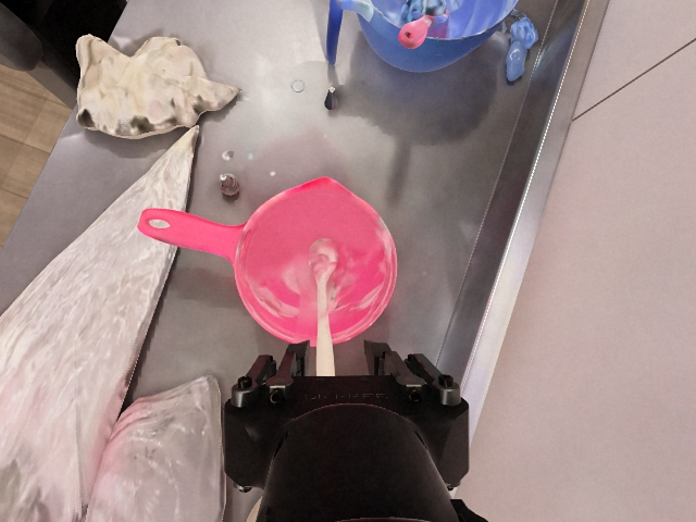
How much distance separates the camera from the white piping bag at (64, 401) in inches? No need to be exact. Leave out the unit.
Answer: 12
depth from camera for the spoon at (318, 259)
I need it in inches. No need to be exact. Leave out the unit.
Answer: 14
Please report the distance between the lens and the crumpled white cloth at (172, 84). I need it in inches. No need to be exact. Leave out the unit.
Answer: 14
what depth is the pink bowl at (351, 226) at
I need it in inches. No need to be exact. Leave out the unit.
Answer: 14
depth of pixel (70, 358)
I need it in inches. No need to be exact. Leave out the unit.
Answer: 12
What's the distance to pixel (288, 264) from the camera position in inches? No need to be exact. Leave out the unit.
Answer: 14
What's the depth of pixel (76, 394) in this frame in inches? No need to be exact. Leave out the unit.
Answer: 12
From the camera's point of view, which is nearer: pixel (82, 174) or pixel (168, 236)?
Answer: pixel (168, 236)
